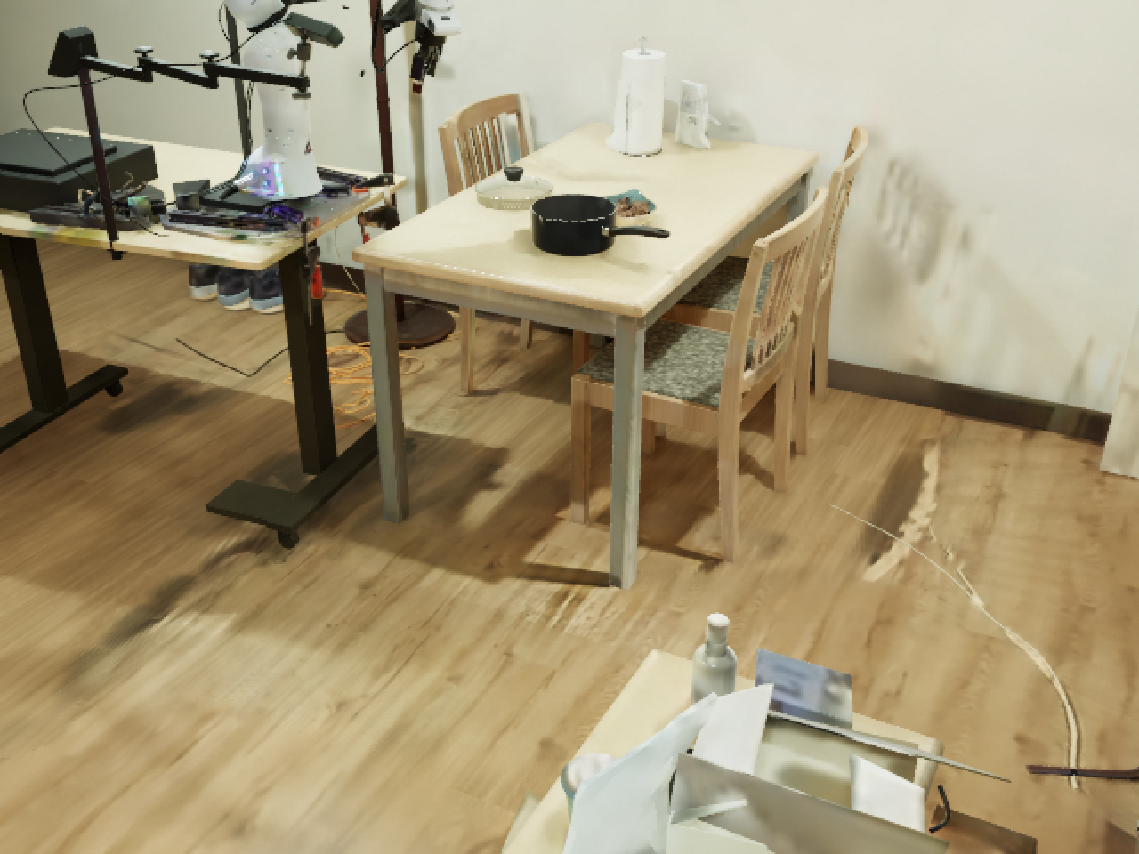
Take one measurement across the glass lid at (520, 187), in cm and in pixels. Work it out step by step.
Physical size ≈ 20.5 cm
Edges: (475, 187), (553, 187)
Size in the image = 553 − 475 = 78 px
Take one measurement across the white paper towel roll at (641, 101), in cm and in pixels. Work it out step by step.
Physical size ≈ 13.9 cm
Edges: (616, 100), (663, 102)
Size in the image = √((663 − 616)² + (102 − 100)²) = 47 px
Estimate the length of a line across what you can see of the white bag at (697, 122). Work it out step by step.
Physical size ≈ 18.7 cm
Edges: (694, 147), (702, 84)
Size in the image = √((702 − 694)² + (147 − 84)²) = 64 px
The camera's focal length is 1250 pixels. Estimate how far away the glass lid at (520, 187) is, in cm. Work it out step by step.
Distance = focal length × physical size / size in the image = 1250 × 20.5 / 78 = 328.5 cm
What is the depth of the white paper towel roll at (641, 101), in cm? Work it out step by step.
Distance = focal length × physical size / size in the image = 1250 × 13.9 / 47 = 369.7 cm
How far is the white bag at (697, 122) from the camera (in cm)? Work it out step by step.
Distance = focal length × physical size / size in the image = 1250 × 18.7 / 64 = 365.2 cm
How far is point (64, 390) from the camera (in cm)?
374.3
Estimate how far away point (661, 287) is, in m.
2.79
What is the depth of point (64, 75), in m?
2.71
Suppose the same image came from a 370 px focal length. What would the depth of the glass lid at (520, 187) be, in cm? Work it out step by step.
Distance = focal length × physical size / size in the image = 370 × 20.5 / 78 = 97.2 cm
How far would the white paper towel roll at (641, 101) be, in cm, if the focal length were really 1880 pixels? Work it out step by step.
Distance = focal length × physical size / size in the image = 1880 × 13.9 / 47 = 556.0 cm
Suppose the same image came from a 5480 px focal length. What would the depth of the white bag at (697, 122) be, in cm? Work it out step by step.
Distance = focal length × physical size / size in the image = 5480 × 18.7 / 64 = 1601.2 cm
